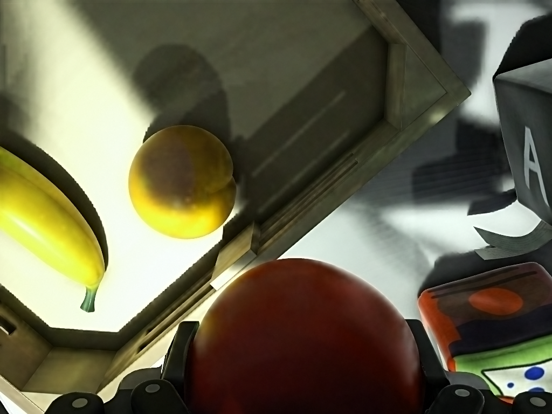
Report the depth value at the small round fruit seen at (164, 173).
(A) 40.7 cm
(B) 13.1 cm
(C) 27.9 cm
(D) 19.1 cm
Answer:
(C)
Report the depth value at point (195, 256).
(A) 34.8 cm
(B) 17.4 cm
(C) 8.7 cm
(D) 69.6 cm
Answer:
(A)
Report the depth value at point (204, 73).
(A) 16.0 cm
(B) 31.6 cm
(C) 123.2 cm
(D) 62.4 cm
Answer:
(B)
